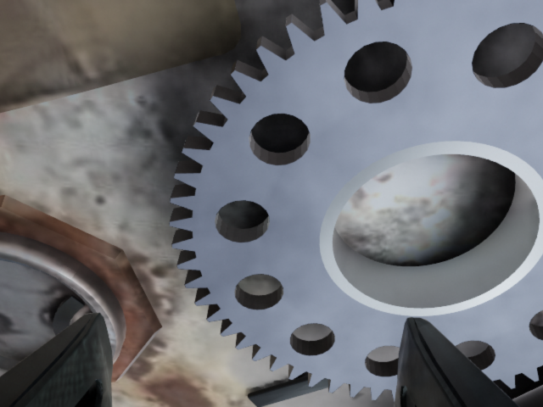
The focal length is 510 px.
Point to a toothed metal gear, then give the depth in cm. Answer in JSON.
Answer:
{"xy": [412, 109], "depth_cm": 9.8}

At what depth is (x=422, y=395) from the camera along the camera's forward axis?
0.262 feet

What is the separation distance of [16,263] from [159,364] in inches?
2.47

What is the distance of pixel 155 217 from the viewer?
14.0 centimetres

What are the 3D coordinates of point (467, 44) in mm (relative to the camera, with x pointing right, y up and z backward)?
(34, 28, -89)

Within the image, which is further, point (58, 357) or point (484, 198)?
point (484, 198)

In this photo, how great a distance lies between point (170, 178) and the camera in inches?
5.18

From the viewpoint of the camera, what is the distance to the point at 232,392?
18.7 centimetres

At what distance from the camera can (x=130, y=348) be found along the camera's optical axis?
0.556 feet

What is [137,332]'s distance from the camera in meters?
0.164

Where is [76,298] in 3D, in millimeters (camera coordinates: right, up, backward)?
(-60, -29, -156)

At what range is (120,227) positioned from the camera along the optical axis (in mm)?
142

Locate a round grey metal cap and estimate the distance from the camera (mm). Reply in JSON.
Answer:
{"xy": [86, 281], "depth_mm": 145}

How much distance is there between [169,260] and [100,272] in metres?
0.020

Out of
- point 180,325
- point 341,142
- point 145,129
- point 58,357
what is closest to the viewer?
point 58,357

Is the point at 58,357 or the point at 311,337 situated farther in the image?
the point at 311,337

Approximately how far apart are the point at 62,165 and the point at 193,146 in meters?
0.047

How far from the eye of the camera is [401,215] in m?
0.136

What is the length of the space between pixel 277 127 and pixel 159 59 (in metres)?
0.031
